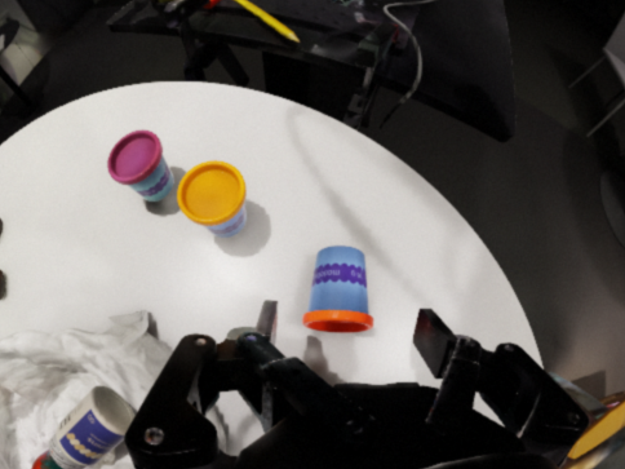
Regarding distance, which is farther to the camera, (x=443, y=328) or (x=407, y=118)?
(x=407, y=118)

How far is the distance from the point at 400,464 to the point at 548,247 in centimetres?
142.9

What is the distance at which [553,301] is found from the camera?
3.286ft

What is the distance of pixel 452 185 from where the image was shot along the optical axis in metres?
1.122

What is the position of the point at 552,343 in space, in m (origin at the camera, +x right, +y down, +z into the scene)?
(0.991, 0.433, 0.948)

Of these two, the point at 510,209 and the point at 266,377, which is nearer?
the point at 266,377

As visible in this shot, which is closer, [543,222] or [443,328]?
[443,328]

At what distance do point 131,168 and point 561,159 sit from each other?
1.820 metres

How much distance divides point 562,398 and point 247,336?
0.121m

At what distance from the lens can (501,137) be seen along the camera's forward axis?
0.294 m

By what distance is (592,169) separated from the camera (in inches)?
49.21

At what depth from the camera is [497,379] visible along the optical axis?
10.8 centimetres

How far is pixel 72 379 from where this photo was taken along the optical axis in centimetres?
20.0

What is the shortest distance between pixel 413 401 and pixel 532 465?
0.175 feet

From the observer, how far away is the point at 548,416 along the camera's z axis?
69 mm

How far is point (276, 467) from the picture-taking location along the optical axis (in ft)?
0.186

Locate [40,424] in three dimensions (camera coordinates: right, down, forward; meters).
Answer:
(-0.270, 0.188, 0.179)
